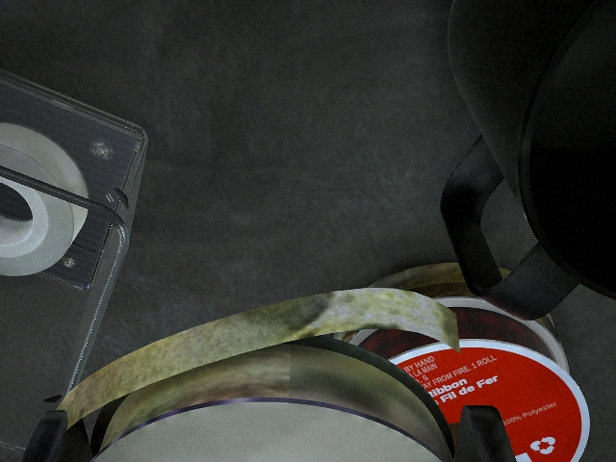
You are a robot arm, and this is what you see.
Input: distance camera the point at [344, 271]
Reply in plain English.
Output: That's 260 mm.
Input: What's the depth of the point at [161, 238] in this frame? Reply in plain English.
Output: About 255 mm.
Input: The point at [434, 344] is how far from the camera? Reply in plain English.
Output: I'd say 220 mm.
Input: How far into the scene is the point at [594, 458], counting from the camera? Reply in plain English.
Output: Estimated at 315 mm.
Input: At what distance from the camera does the point at [48, 421] appear? Reply in plain English.
Output: The point at [48, 421] sits about 126 mm away.
